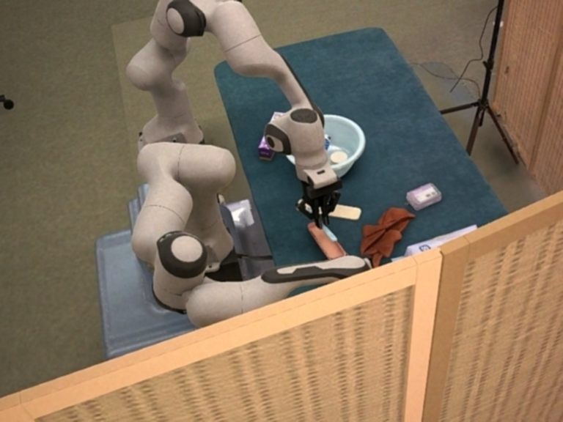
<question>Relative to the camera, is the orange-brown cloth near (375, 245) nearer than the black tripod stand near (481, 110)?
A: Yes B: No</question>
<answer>A</answer>
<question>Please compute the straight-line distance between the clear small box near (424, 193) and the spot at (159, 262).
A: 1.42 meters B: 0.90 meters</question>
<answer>B</answer>
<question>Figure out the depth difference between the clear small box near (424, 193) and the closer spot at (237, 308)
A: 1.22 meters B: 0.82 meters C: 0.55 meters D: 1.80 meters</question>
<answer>C</answer>
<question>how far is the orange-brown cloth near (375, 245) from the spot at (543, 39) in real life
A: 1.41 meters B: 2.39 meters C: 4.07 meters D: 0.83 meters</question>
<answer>A</answer>
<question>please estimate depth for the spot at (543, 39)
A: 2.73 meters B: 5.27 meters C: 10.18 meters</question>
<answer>A</answer>
